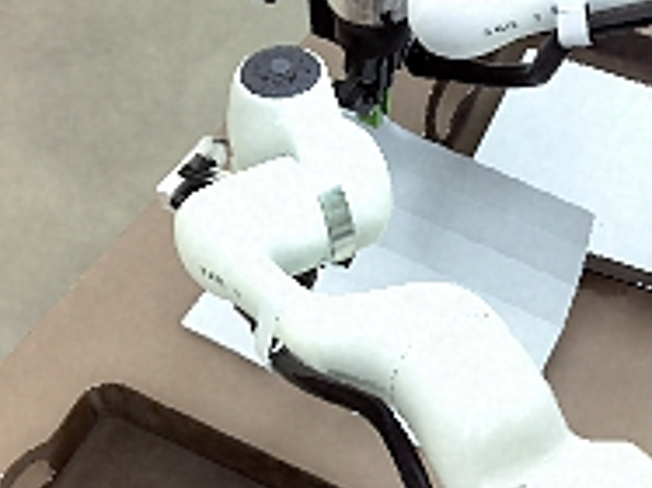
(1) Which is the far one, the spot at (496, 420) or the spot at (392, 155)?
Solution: the spot at (392, 155)
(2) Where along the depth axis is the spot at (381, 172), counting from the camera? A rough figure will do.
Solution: 3.7 m
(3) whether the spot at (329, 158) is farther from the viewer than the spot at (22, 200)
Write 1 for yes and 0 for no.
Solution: 0
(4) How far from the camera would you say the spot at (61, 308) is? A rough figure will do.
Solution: 4.2 m
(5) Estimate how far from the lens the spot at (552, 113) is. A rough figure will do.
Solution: 4.3 m
